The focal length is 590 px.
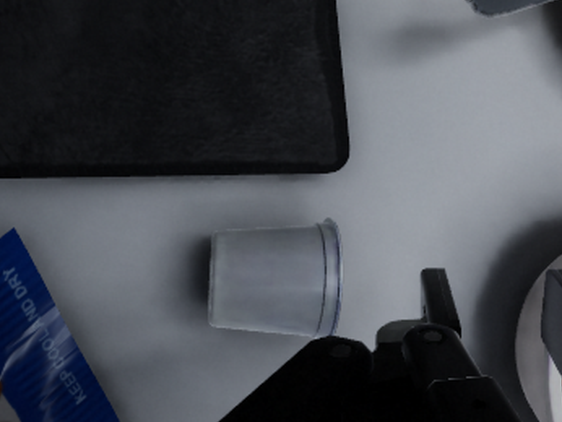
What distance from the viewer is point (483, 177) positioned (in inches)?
11.44

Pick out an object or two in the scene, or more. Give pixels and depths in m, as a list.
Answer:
- small white container (289, 299): 0.214 m

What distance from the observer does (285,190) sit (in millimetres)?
260

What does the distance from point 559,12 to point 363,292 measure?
193 millimetres

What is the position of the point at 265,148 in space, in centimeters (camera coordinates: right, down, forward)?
(-0.5, -2.5, 24.6)

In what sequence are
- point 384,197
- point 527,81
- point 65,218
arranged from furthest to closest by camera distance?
point 527,81 > point 384,197 > point 65,218

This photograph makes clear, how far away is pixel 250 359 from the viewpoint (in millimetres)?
252

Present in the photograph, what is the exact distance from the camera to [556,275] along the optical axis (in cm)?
14.5

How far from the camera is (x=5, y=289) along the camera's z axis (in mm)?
207

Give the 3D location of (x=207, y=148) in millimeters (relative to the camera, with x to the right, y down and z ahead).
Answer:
(-28, -25, 241)

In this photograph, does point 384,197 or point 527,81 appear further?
point 527,81

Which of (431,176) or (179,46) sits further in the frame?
(431,176)

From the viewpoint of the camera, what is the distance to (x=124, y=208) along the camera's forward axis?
24.1 centimetres

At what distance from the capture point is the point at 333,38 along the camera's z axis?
26.1cm

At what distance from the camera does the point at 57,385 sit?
0.208 meters

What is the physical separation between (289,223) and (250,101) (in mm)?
54

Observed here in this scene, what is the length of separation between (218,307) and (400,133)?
0.124m

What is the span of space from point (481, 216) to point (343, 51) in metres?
0.107
